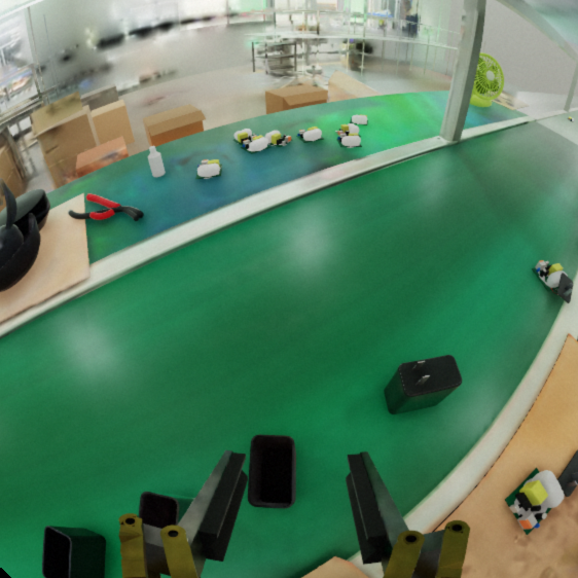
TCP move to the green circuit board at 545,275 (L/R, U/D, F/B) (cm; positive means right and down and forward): (36.4, -11.1, 19.3)
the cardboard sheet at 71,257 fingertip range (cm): 42.4
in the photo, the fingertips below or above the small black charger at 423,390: below
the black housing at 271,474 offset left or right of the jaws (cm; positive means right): -2.3
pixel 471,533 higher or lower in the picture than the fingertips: lower
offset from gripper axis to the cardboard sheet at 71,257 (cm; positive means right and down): (-34.7, -13.7)
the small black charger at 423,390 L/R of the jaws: right
